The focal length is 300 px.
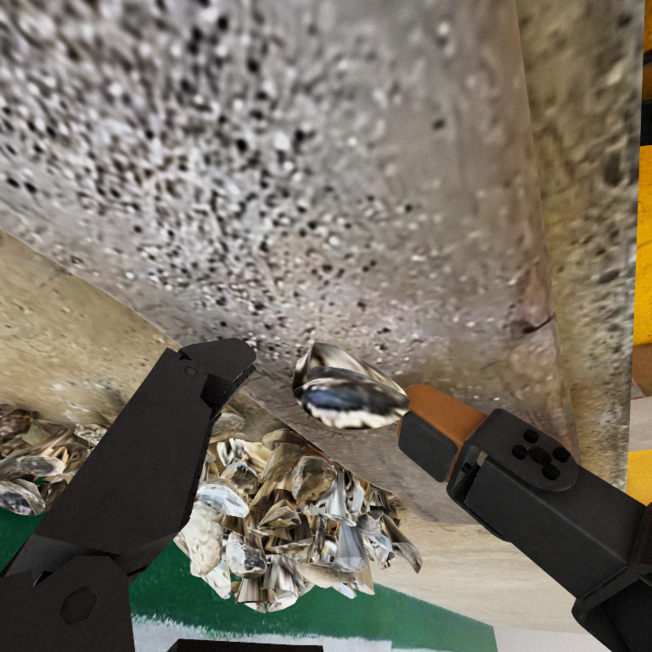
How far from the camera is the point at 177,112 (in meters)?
0.07

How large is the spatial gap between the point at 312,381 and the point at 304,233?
2.12 inches

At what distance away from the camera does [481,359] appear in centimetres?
12.1

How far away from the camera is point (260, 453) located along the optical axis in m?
0.25

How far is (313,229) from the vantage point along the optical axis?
9.0 centimetres

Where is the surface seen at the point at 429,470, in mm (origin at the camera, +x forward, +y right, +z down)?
(114, 39, 54)

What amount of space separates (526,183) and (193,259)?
0.331 feet

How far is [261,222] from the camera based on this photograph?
91 mm

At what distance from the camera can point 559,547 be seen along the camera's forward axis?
0.09 metres

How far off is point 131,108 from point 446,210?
0.270 feet

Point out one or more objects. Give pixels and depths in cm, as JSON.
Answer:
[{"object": "oyster shell", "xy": [324, 384], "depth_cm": 11.9}]

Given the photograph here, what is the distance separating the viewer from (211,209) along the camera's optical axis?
9.0 cm

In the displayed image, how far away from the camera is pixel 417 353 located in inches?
4.89

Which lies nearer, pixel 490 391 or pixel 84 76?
pixel 84 76

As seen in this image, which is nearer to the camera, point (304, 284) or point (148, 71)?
point (148, 71)

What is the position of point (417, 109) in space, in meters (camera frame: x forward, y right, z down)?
(0.065, 0.020, -0.046)

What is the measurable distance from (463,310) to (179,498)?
0.10m

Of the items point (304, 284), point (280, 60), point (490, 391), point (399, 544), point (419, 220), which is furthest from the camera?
point (399, 544)
